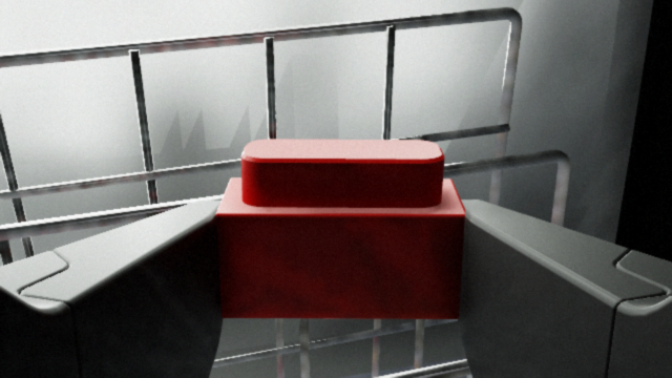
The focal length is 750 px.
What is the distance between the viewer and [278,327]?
20.3 centimetres

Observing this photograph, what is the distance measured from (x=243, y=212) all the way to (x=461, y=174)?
0.07 m

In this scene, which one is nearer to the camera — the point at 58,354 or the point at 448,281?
the point at 58,354

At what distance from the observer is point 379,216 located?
9.6 cm

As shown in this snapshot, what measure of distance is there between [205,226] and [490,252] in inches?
1.33

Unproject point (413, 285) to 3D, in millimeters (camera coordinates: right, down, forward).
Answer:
(10, 13, 99)

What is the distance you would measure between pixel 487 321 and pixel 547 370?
0.056 feet

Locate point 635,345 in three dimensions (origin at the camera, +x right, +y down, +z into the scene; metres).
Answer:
(0.022, 0.011, 0.055)

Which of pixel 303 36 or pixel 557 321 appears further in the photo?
pixel 303 36

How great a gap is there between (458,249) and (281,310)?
25mm

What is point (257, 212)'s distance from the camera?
0.317 feet

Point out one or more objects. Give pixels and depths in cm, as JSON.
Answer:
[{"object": "wire basket", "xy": [109, 50], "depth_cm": 15.4}]

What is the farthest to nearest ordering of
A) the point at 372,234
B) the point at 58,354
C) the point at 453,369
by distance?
the point at 453,369, the point at 372,234, the point at 58,354

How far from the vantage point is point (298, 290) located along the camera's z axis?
100mm

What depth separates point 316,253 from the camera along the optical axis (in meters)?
0.10

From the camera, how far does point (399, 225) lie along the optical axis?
97 millimetres

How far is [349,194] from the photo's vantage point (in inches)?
3.86

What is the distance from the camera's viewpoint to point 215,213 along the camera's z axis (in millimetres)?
97
